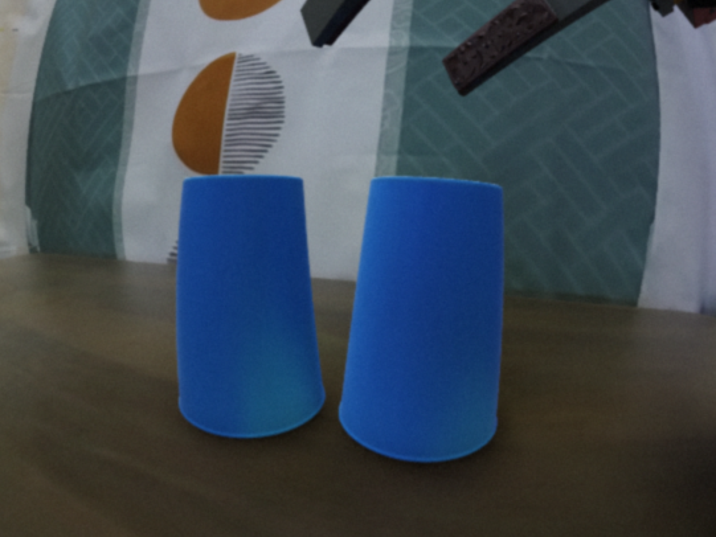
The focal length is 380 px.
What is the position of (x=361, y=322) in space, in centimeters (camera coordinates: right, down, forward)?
(0.1, 1.6, 11.4)

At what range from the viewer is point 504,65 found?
0.131m

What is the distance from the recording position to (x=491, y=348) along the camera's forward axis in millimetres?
107

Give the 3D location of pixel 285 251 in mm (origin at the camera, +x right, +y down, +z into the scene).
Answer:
(-23, -5, 116)

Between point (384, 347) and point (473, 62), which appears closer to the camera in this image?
point (384, 347)

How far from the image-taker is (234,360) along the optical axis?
0.363 ft

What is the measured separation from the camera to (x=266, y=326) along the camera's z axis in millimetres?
113

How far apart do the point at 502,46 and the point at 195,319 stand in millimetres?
150

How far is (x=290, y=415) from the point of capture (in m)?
0.120

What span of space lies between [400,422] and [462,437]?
0.068ft

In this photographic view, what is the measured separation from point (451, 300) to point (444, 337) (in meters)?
0.011

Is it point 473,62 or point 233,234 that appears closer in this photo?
point 233,234

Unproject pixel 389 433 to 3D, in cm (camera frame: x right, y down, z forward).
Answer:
(0.9, 5.0, 10.7)

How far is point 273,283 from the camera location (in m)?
0.114

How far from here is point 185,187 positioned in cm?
11.1

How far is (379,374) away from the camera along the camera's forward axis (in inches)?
4.25

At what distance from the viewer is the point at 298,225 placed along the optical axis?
12.2 centimetres

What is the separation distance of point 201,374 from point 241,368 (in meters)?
0.015

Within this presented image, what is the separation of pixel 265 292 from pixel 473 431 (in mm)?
78

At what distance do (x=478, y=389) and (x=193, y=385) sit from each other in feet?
0.301
